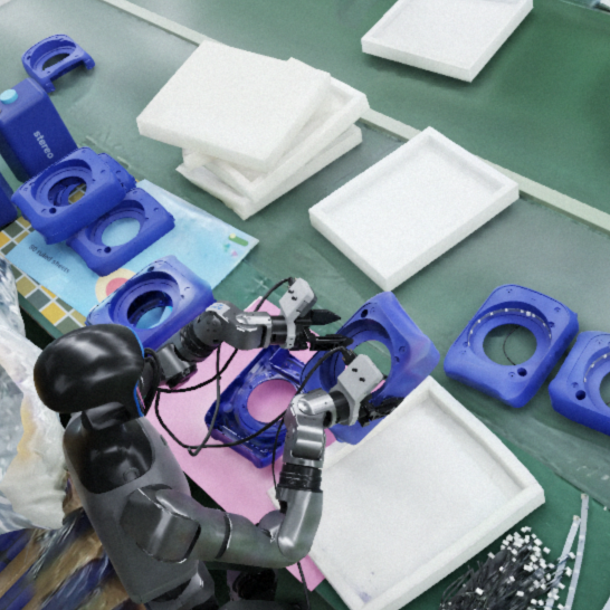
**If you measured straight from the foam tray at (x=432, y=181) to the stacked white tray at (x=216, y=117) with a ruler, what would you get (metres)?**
0.50

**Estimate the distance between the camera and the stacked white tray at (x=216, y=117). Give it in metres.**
1.91

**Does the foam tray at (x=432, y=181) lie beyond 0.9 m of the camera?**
Yes.

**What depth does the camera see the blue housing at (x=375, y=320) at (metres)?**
1.41

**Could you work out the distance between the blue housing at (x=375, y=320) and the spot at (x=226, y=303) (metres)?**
0.25

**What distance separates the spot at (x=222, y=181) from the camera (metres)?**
2.05

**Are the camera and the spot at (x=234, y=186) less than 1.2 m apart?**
No.

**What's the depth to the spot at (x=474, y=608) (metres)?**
1.28

